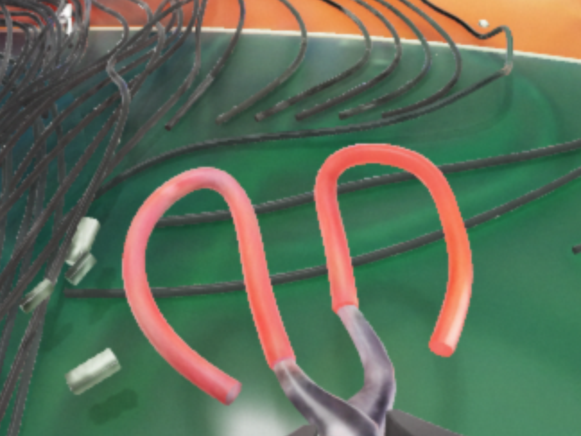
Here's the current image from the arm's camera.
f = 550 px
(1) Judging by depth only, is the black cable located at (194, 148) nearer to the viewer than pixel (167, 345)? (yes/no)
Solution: no
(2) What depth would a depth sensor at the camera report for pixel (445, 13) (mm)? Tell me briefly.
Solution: About 310 mm from the camera.
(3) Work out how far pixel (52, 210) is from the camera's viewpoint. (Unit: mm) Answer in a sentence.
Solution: I'd say 212 mm.
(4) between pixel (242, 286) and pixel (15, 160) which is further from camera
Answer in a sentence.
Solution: My answer is pixel (15, 160).
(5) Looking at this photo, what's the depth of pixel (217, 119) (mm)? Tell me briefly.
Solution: 253 mm, roughly.
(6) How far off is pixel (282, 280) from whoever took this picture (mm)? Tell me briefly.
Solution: Depth: 193 mm.
